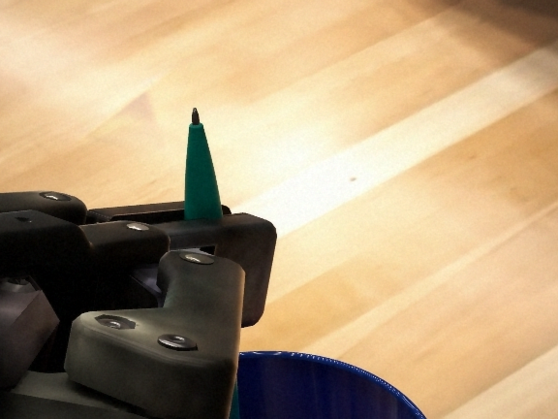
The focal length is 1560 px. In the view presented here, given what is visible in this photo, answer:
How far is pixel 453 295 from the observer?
1.614 feet

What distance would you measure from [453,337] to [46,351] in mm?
259

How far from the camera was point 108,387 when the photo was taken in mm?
206

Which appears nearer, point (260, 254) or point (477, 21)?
point (260, 254)

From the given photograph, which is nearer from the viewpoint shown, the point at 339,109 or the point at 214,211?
the point at 214,211

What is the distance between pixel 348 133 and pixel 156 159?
0.07 m

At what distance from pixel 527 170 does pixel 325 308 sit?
0.322ft

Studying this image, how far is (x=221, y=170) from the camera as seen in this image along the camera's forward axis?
567mm

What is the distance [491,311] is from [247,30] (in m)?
0.21

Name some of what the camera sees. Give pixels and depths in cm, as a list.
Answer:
- green pen (201, 183): 29.4 cm

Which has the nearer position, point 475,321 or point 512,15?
point 475,321

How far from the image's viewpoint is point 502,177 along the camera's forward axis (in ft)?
1.78

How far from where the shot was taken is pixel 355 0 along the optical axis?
0.66 meters

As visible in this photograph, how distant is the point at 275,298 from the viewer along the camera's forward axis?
502 mm

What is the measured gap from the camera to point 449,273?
501mm

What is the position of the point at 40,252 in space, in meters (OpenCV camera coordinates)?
(-0.037, 0.007, 0.239)

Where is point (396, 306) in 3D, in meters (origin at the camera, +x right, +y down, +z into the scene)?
(0.037, 0.030, 0.491)

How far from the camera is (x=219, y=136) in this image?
1.924 ft
